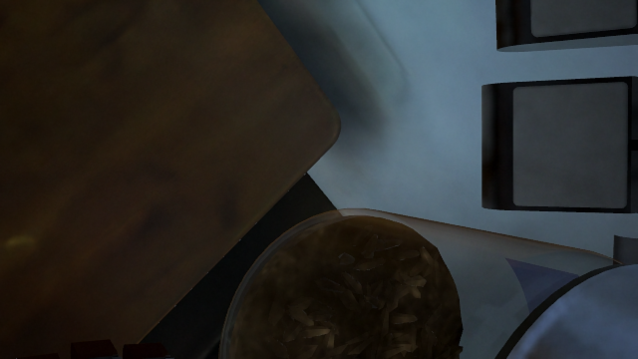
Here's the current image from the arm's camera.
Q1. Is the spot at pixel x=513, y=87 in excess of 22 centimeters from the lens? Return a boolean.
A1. False

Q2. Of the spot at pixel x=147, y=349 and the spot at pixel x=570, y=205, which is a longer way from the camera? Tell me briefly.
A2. Probably the spot at pixel x=147, y=349.

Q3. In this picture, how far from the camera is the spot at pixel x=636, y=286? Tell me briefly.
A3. 10.7 centimeters.

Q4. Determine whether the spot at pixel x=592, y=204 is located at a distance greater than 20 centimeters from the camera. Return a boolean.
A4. False

